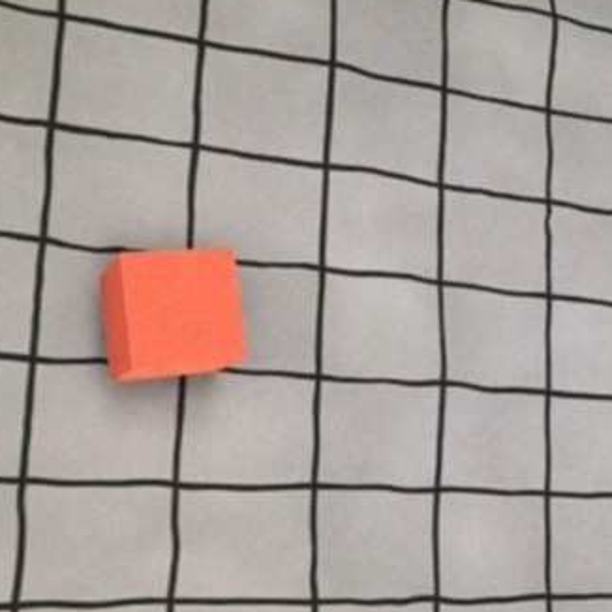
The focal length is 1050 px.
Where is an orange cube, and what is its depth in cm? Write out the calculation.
Position in the image: (158, 318)
Opposite edges: (166, 249), (178, 375)
Size in the image = √((178 − 166)² + (375 − 249)²) = 127 px
Physical size ≈ 4.1 cm
Depth = focal length × physical size ÷ size in the image = 1050 × 4.1 ÷ 127 = 33.9 cm
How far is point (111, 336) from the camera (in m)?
0.335
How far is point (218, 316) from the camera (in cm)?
32.3
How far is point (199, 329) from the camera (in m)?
0.320
